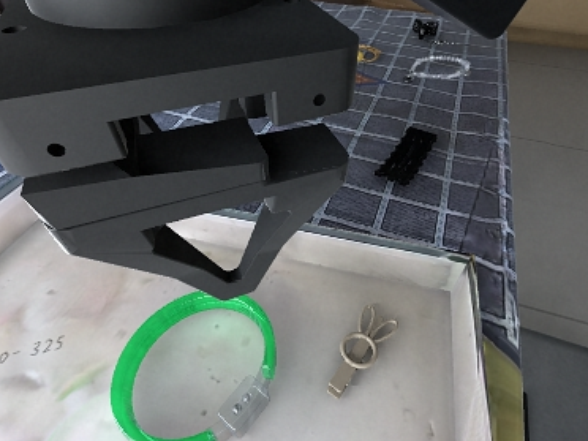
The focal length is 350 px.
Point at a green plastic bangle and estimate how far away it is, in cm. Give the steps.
Location: (245, 411)
Edges: (115, 368), (270, 384)
Span in pixels = √((270 − 115)² + (384 − 368)²) = 156 px
True span ≈ 7.2 cm
Distance = focal length × true span ÷ span in pixels = 350 × 7.2 ÷ 156 = 16.2 cm
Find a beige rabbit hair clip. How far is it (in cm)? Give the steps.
Location: (358, 354)
Edges: (330, 395), (381, 316)
Span in pixels = √((381 − 330)² + (395 − 316)²) = 94 px
True span ≈ 5.0 cm
Distance = focal length × true span ÷ span in pixels = 350 × 5.0 ÷ 94 = 18.6 cm
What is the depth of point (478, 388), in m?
0.146
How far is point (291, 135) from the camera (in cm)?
9.4
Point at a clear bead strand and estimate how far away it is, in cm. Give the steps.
Location: (467, 70)
Edges: (409, 70), (471, 63)
Span in pixels = √((471 − 409)² + (70 − 63)²) = 62 px
True span ≈ 8.3 cm
Distance = focal length × true span ÷ span in pixels = 350 × 8.3 ÷ 62 = 46.9 cm
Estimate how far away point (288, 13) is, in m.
0.076
